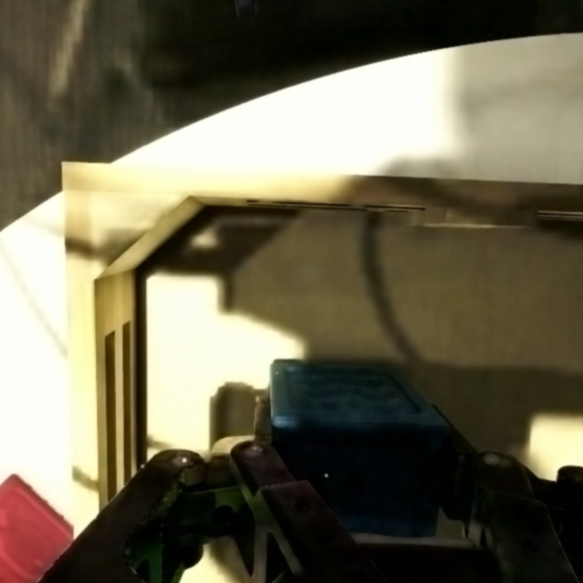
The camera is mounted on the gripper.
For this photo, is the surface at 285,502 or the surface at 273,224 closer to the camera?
The surface at 285,502.

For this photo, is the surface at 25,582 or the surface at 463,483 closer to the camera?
The surface at 463,483.

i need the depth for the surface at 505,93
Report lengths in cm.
19 centimeters.

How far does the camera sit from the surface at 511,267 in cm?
20 centimeters.

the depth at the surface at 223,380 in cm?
19 centimeters.

